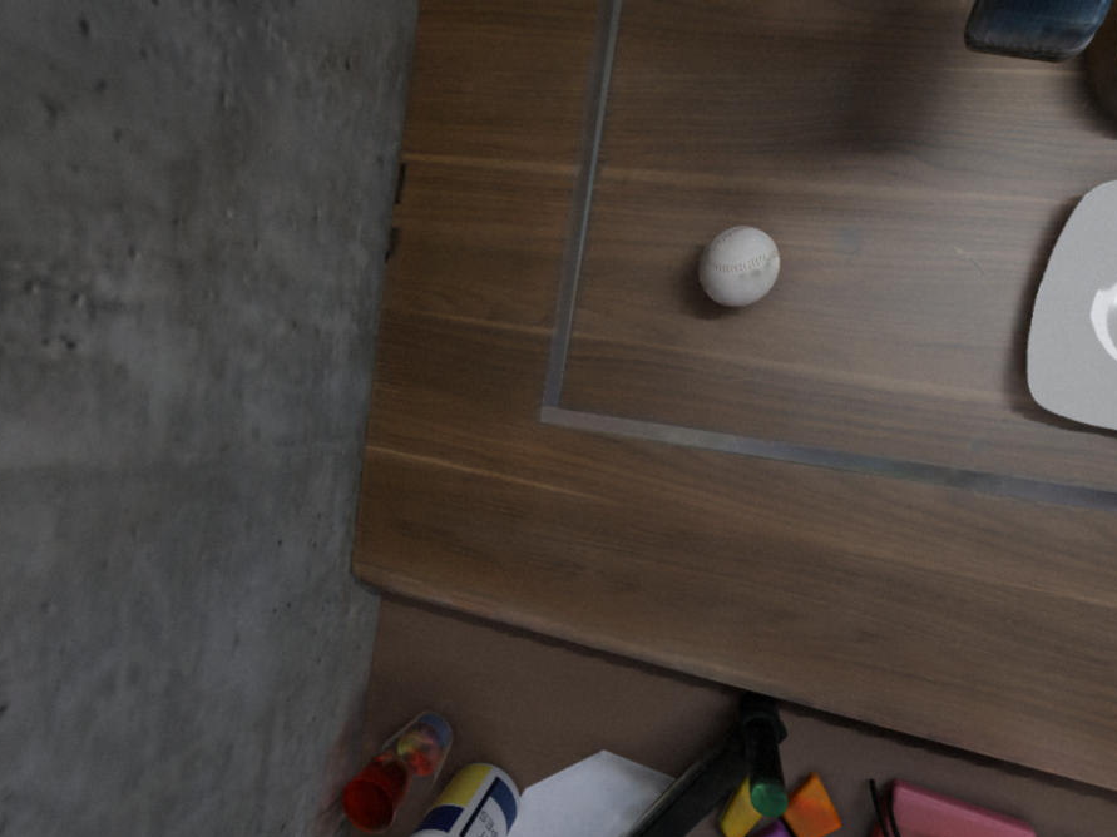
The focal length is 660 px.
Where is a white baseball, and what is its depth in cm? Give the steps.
Pixel: (735, 249)
Opposite edges: (712, 239), (765, 293)
Size in the image = sqrt((765 - 712)^2 + (293 - 239)^2) = 76 px
Physical size: about 7.2 cm
Distance = focal length * physical size / size in the image = 660 * 7.2 / 76 = 62.5 cm
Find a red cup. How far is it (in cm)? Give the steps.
Pixel: (382, 786)
Opposite edges: (350, 781), (399, 805)
Size in the image = sqrt((399 - 350)^2 + (805 - 781)^2) = 55 px
Physical size: about 7.3 cm
Distance = focal length * physical size / size in the image = 660 * 7.3 / 55 = 87.6 cm
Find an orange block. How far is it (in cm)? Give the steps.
Pixel: (802, 808)
Opposite edges: (786, 820), (829, 798)
Size in the image = sqrt((829 - 786)^2 + (820 - 798)^2) = 48 px
Physical size: about 6.0 cm
Distance = focal length * physical size / size in the image = 660 * 6.0 / 48 = 82.5 cm
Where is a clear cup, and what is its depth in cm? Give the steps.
Pixel: (424, 746)
Opposite edges: (402, 728), (438, 773)
Size in the image = sqrt((438 - 402)^2 + (773 - 728)^2) = 58 px
Physical size: about 7.7 cm
Distance = focal length * physical size / size in the image = 660 * 7.7 / 58 = 87.6 cm
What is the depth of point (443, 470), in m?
0.798
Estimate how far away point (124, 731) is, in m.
0.565
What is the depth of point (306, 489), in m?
0.740
